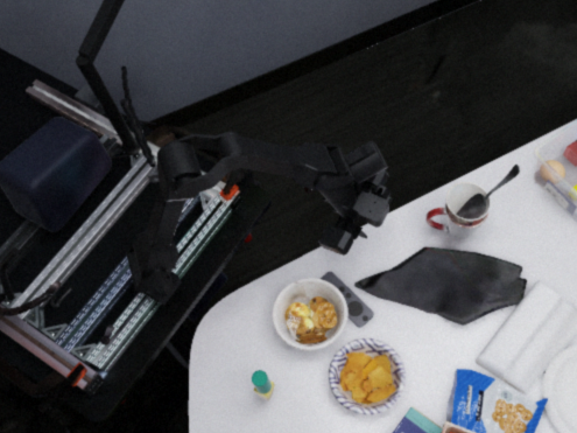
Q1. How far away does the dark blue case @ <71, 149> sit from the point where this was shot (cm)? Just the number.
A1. 140

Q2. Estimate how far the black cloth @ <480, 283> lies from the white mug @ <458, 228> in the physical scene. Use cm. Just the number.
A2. 13

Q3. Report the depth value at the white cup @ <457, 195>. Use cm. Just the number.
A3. 145

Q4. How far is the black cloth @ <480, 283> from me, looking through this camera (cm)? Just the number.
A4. 144

